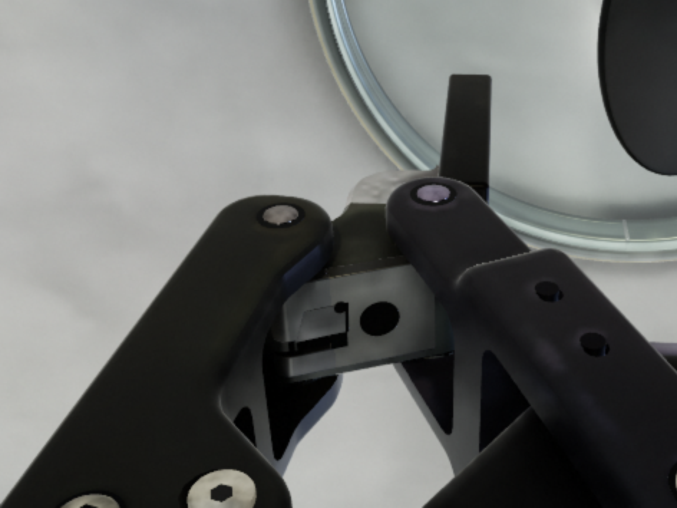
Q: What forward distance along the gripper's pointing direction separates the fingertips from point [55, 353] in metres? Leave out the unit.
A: 0.088
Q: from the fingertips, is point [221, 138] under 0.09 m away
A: nope
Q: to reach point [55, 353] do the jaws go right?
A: nope
